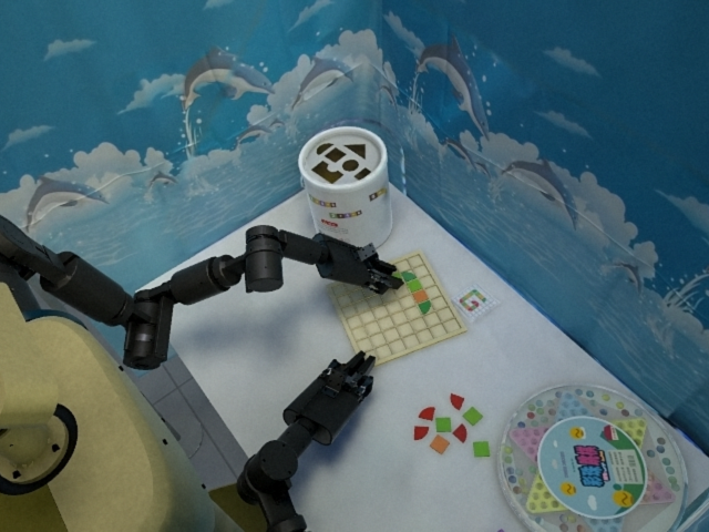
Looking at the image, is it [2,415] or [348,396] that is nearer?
[2,415]

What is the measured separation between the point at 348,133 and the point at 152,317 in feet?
1.784

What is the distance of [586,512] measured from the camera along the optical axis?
0.978 m

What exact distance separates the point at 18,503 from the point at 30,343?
17.4 cm

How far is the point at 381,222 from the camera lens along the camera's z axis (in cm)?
131.9

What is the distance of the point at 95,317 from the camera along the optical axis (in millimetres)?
1015

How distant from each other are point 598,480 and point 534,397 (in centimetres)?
17.0

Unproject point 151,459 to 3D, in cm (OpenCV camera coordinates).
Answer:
(-18.9, 17.9, 56.9)

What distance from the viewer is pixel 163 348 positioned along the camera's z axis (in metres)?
1.090

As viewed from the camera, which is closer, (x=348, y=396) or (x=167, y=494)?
(x=167, y=494)

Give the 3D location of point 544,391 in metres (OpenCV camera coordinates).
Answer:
(0.340, 0.225, 1.111)

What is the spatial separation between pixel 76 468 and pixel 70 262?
1.537ft

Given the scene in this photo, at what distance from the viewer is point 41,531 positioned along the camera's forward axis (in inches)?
21.15

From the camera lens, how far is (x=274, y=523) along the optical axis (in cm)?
85.7

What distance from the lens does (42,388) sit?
1.501ft

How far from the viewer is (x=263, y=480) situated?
33.79 inches

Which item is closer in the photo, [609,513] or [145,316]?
[609,513]
